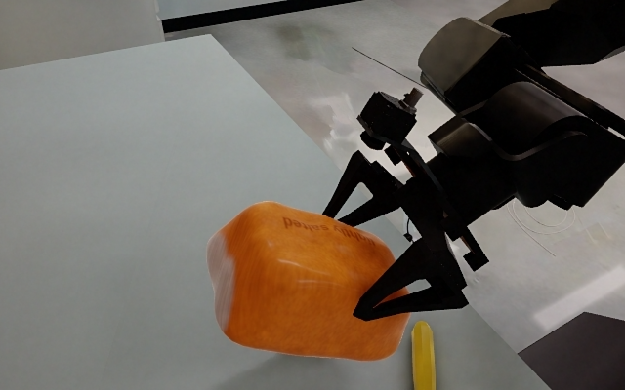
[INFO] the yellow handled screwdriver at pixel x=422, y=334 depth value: 44.2 cm.
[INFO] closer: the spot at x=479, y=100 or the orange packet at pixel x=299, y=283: The orange packet at pixel x=299, y=283.
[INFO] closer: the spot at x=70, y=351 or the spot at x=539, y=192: The spot at x=539, y=192.
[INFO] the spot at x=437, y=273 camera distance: 30.0 cm.
